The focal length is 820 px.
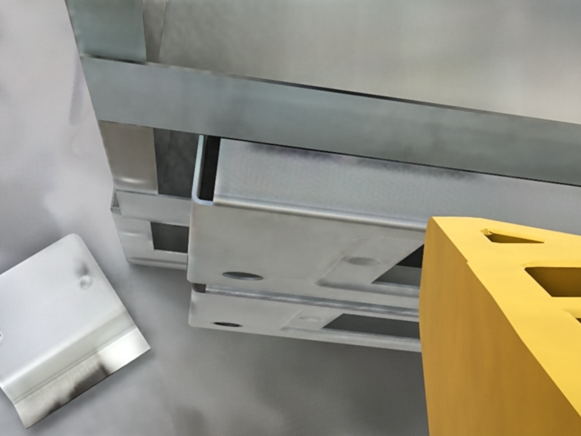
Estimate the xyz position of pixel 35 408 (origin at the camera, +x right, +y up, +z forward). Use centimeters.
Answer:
(-10.7, -8.0, 34.3)

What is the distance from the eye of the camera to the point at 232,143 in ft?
0.507

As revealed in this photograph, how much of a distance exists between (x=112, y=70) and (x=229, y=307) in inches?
4.84

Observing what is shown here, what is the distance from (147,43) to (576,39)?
0.109 metres

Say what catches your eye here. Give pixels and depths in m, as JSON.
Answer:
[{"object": "silver clip", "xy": [42, 332], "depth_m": 0.347}]

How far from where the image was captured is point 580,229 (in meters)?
0.160

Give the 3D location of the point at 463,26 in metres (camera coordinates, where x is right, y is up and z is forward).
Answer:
(0.044, 0.048, 0.206)

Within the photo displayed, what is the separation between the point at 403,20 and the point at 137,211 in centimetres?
11.0

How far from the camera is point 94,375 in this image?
349 millimetres

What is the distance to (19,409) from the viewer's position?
34.4 cm

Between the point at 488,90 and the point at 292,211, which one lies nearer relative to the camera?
the point at 292,211

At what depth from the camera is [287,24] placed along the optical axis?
200 mm

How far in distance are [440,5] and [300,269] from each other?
0.075m

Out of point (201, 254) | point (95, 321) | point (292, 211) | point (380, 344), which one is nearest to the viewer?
point (292, 211)

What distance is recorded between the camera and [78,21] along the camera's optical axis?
0.467 feet

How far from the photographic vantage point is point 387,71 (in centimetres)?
20.0

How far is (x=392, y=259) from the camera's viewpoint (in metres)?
0.191

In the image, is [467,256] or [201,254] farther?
[201,254]
